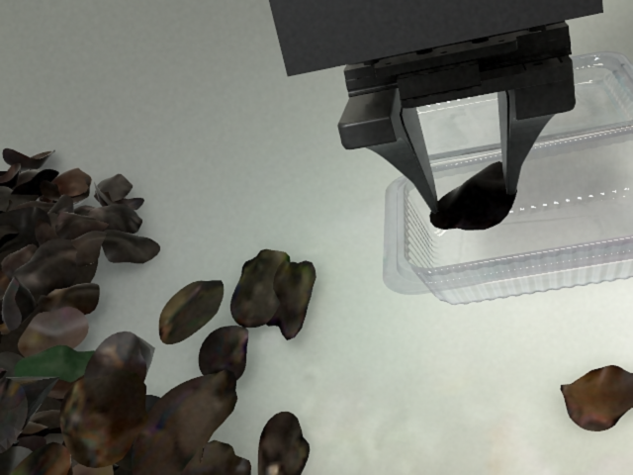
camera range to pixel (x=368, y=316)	43.7 centimeters
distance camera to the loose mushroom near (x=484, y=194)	36.7 centimeters
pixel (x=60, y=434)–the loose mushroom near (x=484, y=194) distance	26.4 centimeters
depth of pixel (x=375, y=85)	27.4 centimeters
